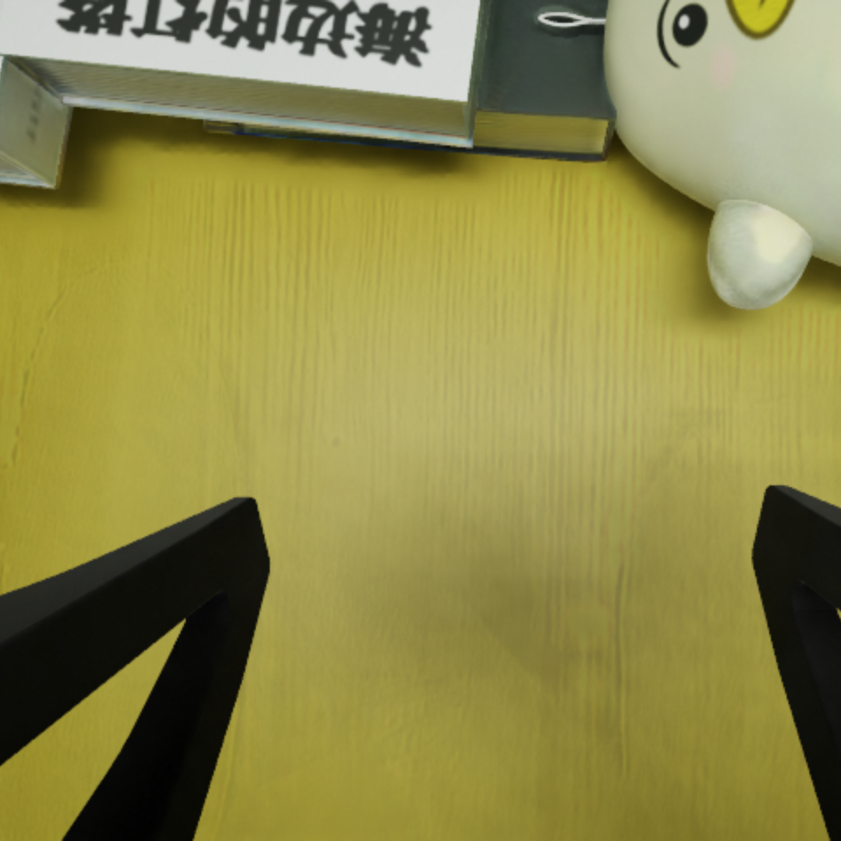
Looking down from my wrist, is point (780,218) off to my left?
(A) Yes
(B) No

B

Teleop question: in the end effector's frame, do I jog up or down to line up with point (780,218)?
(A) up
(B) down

A

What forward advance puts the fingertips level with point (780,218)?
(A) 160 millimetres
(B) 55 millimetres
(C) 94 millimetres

A

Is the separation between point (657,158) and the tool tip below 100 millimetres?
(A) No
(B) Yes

A

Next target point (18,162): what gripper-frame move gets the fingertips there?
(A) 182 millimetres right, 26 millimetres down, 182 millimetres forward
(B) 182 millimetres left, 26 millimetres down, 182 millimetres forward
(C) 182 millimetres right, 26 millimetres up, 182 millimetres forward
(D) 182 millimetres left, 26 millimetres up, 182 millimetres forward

D

